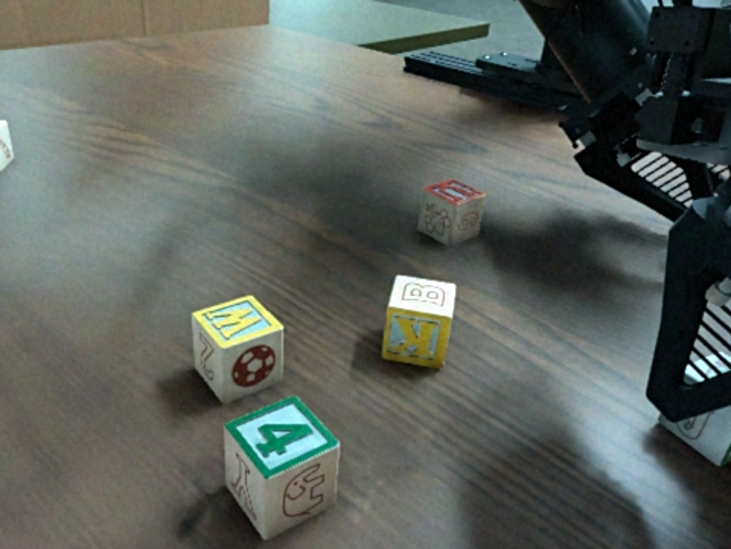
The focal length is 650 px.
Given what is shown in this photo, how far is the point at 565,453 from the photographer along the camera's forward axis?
0.873ft

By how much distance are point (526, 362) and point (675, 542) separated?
10.4 cm

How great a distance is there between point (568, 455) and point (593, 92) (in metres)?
0.247

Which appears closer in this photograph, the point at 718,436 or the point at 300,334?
the point at 718,436

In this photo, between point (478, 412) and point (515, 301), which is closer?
point (478, 412)

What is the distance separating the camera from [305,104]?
0.672 metres

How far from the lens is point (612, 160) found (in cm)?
39.7

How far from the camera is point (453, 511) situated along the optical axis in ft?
0.773

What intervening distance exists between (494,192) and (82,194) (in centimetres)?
30.0

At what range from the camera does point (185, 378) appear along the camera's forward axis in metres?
0.285

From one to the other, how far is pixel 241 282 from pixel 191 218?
8.8 cm

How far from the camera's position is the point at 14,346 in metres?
0.293

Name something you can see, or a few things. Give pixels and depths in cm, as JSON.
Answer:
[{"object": "block", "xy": [410, 339], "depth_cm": 30.1}]

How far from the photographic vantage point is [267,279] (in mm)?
363

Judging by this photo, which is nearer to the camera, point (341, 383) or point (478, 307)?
point (341, 383)

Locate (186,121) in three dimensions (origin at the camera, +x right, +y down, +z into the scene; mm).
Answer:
(-166, -142, 595)

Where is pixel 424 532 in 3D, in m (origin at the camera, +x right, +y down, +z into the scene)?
(0.020, 0.090, 0.226)

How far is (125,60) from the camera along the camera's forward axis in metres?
0.780
